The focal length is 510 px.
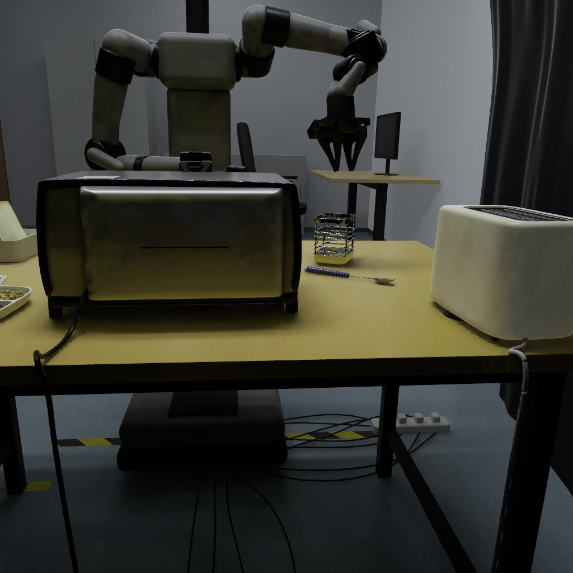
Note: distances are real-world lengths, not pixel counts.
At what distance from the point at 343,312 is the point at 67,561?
0.94 meters

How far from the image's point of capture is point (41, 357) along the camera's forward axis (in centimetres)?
58.5

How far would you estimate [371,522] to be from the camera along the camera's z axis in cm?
134.1

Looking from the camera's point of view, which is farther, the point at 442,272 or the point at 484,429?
the point at 484,429

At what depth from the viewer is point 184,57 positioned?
1.30 m

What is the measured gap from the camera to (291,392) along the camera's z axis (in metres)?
2.04

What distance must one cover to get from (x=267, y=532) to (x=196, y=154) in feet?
3.10

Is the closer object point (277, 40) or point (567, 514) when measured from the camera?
point (277, 40)

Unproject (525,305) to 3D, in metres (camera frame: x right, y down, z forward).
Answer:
(0.309, 0.025, 0.660)

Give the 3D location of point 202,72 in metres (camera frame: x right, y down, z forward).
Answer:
(-0.217, -0.551, 1.313)

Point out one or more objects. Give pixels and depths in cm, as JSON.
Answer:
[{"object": "electric oven", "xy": [132, 257], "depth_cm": 70.1}, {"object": "utensil", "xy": [330, 272], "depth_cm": 102.3}, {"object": "toaster power cord", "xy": [525, 364], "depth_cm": 62.4}, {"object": "wire cutlery holder", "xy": [342, 257], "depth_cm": 109.5}, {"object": "black oven power cord", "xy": [58, 466], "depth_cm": 60.2}, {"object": "white toaster", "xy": [484, 287], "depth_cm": 69.0}]

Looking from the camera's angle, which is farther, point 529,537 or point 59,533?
point 59,533

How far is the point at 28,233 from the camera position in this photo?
120.5 cm

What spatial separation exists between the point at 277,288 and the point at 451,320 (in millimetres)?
272

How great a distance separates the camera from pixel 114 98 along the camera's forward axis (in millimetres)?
1265

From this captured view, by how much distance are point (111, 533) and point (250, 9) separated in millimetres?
1349

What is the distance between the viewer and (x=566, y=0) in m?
1.57

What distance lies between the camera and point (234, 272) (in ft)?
2.38
